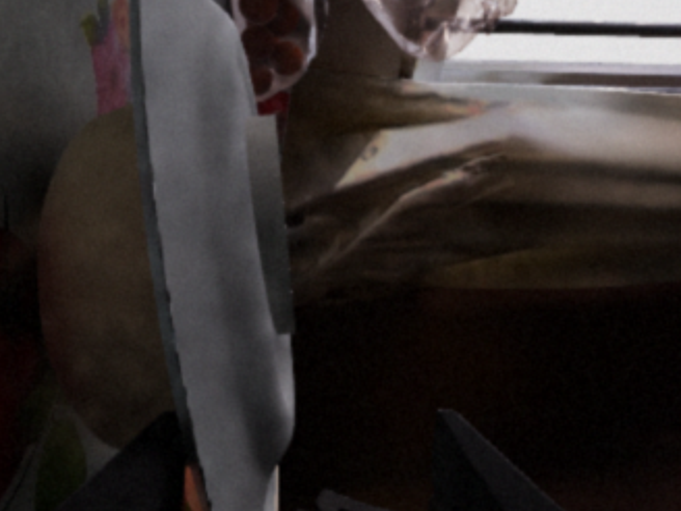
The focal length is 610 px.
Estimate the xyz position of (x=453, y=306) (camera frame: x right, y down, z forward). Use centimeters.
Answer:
(23.7, 10.0, 132.2)

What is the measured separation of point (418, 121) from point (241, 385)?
81.5 cm

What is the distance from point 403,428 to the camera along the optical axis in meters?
1.210

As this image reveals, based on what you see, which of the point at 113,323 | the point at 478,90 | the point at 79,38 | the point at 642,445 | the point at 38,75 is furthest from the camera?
the point at 642,445

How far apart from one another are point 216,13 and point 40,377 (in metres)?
0.115

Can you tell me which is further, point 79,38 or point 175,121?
point 79,38

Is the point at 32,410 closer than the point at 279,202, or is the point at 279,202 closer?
the point at 279,202

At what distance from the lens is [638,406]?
4.097ft

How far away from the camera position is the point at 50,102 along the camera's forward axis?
0.170m

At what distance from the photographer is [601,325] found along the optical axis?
131.8cm

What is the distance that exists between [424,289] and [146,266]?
1.194m

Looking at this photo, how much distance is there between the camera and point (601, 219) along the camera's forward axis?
0.867 meters

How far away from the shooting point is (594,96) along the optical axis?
36.08 inches

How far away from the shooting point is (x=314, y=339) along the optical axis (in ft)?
4.192

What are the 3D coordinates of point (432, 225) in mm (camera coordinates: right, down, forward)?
(128, -46, 856)

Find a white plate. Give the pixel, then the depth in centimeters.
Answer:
(214, 171), 11.6 centimeters

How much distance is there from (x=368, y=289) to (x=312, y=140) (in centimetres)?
24.0

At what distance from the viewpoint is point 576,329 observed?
4.304 feet
